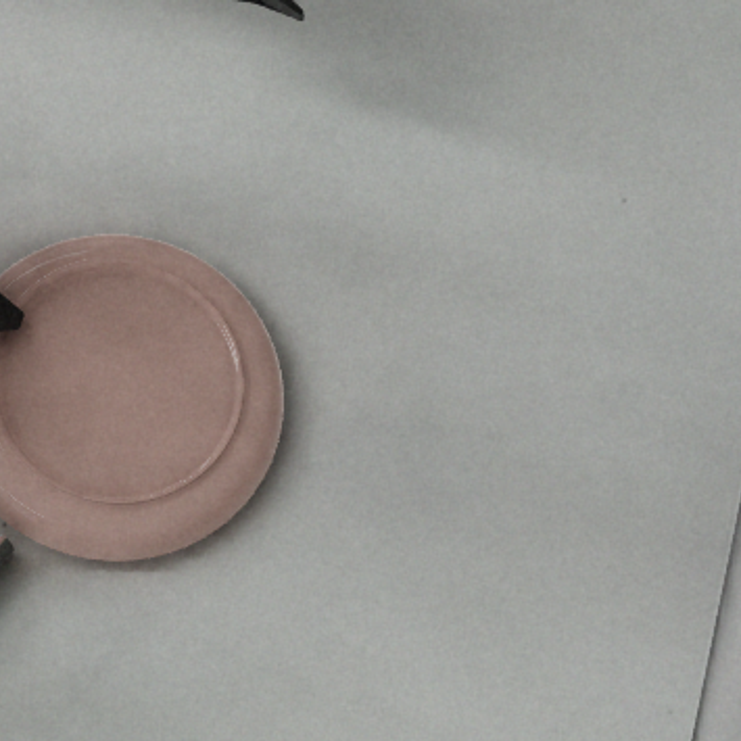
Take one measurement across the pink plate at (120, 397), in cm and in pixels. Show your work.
True span ≈ 19.4 cm
Opposite edges: (24, 534), (208, 263)
Span in the image = √((208 − 24)² + (534 − 263)²) = 328 px
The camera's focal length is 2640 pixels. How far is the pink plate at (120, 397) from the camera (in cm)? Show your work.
Distance = focal length × true span / span in the image = 2640 × 19.4 / 328 = 156.1 cm
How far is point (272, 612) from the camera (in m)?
1.52
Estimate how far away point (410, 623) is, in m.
1.53
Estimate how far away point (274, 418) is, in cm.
153.2
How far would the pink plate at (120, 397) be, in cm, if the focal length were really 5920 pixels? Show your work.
Distance = focal length × true span / span in the image = 5920 × 19.4 / 328 = 350.1 cm
